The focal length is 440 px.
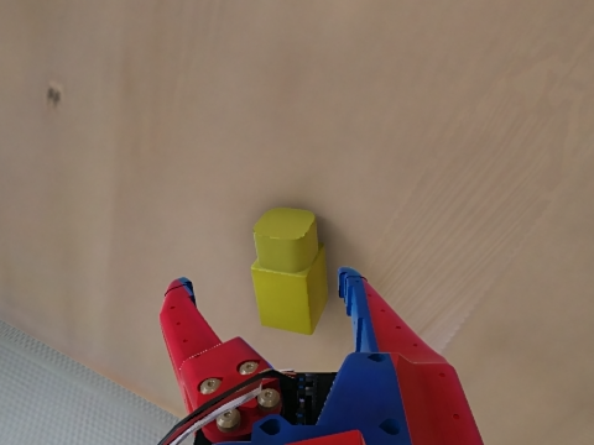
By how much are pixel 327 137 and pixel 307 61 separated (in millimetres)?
35

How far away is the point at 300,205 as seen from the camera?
0.234 metres

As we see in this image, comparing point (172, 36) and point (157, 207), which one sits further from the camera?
point (157, 207)

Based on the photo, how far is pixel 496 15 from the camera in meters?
0.158

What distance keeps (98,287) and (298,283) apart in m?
0.195

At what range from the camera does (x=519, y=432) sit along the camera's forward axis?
265mm

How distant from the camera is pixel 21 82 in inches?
10.12

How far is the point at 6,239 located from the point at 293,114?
273 millimetres

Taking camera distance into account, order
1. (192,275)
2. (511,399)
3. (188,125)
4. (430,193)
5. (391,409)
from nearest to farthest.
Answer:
(391,409), (430,193), (188,125), (511,399), (192,275)

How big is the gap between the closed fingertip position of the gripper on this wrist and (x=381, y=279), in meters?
0.071

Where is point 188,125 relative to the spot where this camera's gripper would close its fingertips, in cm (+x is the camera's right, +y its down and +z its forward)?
(-6.0, -7.2, 4.7)

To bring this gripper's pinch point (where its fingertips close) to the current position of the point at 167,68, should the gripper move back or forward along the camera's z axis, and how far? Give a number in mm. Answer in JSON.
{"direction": "forward", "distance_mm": 33}

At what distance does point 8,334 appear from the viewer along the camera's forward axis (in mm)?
483

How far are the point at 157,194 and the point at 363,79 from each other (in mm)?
144

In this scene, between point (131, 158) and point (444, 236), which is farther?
point (131, 158)

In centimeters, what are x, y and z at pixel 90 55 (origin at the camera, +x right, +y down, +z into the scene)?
(-10.6, -8.6, 23.0)

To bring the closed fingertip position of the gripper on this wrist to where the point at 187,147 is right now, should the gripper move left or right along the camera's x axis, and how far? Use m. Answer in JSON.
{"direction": "left", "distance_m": 0.063}

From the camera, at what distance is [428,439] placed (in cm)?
9.3

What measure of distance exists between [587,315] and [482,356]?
0.195 ft

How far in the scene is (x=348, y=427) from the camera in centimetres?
9.2

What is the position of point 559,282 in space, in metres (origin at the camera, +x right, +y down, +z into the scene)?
(0.124, 0.028, 0.204)

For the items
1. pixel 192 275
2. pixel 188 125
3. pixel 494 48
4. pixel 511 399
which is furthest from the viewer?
pixel 192 275

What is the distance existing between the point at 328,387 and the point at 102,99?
206 mm

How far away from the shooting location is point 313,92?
7.80 inches

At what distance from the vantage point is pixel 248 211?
0.249 meters

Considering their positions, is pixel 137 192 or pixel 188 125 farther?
pixel 137 192

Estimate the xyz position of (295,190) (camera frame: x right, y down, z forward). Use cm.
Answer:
(-0.1, -1.6, 23.0)
